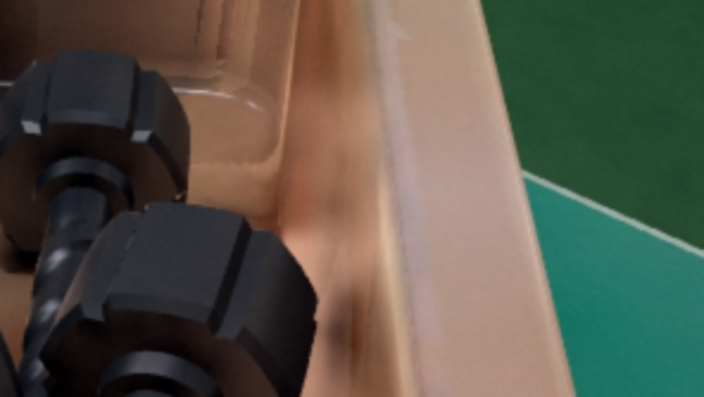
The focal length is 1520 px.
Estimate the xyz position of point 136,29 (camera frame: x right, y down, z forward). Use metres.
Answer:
(-0.032, -0.025, 0.228)

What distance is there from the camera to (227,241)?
150 mm

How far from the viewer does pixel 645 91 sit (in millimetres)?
1579

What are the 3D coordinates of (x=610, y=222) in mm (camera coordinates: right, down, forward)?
(38, 3, 225)

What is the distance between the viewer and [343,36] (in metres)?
0.164

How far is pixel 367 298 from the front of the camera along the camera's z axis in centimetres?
13.4

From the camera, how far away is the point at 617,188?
1.444 m

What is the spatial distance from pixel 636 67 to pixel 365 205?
1.509m

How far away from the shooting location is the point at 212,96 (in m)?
0.234

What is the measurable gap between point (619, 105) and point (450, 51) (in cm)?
143.8

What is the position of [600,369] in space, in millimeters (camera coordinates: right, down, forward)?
(32, 22, 201)

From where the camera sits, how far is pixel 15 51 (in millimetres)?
229

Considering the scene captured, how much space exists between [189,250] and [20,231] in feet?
0.176

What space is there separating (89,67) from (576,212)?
77mm

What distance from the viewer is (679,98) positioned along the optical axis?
1575mm

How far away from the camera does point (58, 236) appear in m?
0.179

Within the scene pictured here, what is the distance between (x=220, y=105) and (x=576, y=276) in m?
0.060

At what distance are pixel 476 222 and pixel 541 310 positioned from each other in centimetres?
1.1
